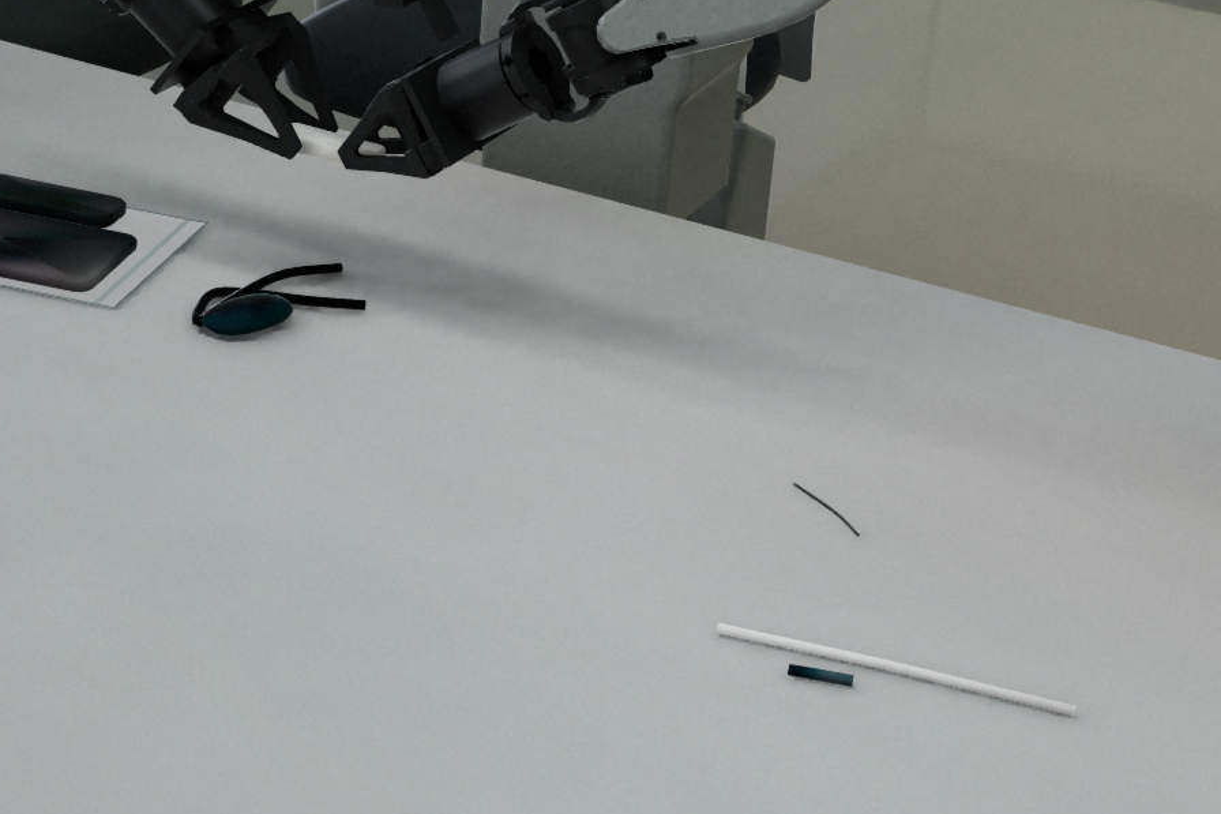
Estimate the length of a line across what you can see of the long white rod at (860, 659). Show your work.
True span ~ 21.7 cm
Edges: (717, 626), (1076, 710)
Span in the image = sqrt((1076 - 717)**2 + (710 - 626)**2) = 369 px
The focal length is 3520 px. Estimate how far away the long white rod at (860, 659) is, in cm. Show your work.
Depth = focal length * true span / span in the image = 3520 * 21.7 / 369 = 207.0 cm
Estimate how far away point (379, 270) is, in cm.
252.4
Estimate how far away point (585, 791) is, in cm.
190.9
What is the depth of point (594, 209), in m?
2.67
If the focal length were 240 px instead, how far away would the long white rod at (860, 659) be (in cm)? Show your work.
Depth = focal length * true span / span in the image = 240 * 21.7 / 369 = 14.1 cm
